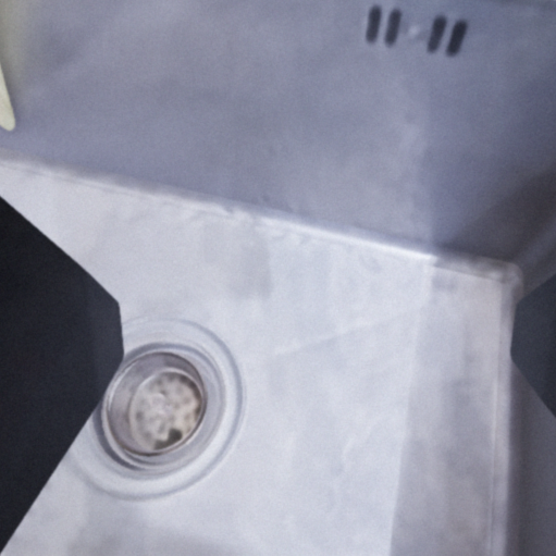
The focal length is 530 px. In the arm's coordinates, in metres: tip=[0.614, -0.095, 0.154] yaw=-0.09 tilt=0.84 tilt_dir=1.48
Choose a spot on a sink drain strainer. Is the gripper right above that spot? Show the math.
Sink drain strainer: at (167, 424)
Where the gripper would land: (295, 473)
Offset right in the picture ≈ -0.090 m
Offset up in the picture ≈ 0.035 m
Picture right, in the arm's axes = (cos(yaw), sin(yaw)) = (cos(-0.09), sin(-0.09)) = (0.996, -0.090)
Picture up, in the arm's axes = (-sin(yaw), cos(yaw)) = (0.090, 0.996)
Move = offset right · picture right + offset up · picture up = -0.090 · (0.996, -0.090) + 0.035 · (0.090, 0.996) = (-0.086, 0.043) m
Goal = tip + move = (0.614, -0.095) + (-0.086, 0.043) = (0.528, -0.052) m
Length of the move = √((-0.086)² + 0.043²) = 0.096 m
Lined up (within 0.02 m)? 0.096 ≥ 0.02, so no
